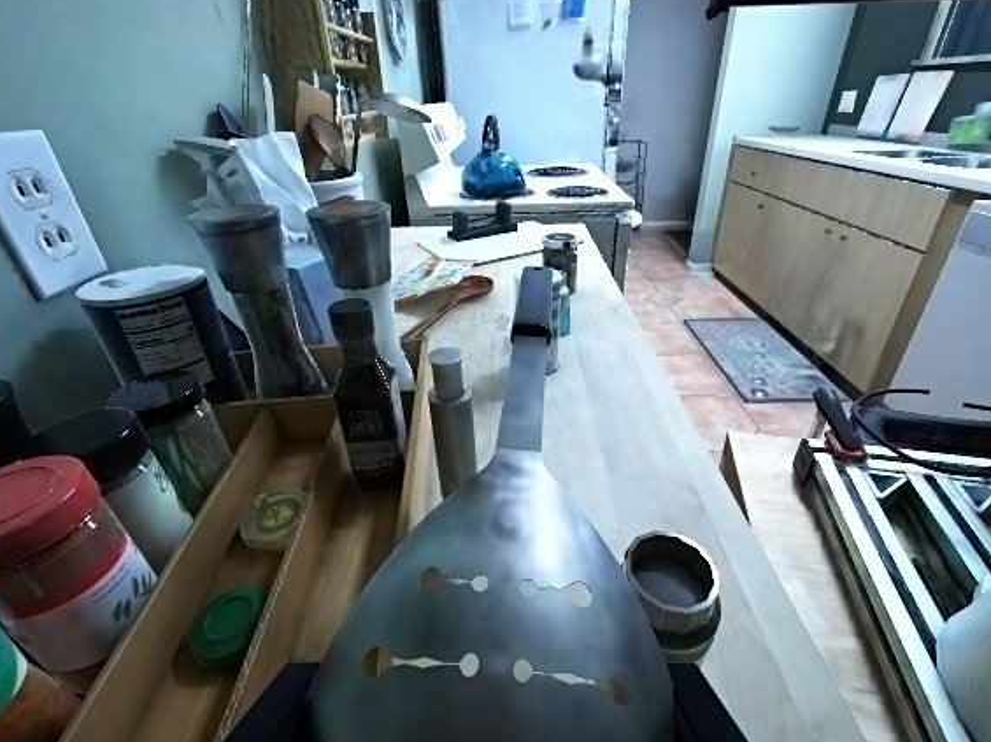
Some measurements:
Do you need to move left to be aligned with the pepper grinder @ (269, 348)?
Yes
Do you need to move left to be aligned with the dark small bottle @ (384, 453)?
Yes
Do you need to move left to be aligned with the slim metallic cylinder @ (449, 414)?
Yes
Is the pepper grinder @ (269, 348) still farther away than 10 cm along the line the tool tip is pointing?
Yes
Distance the end effector must still advance to draw level with the dark small bottle @ (384, 453) in cm? No need to be exact. Number only.
25
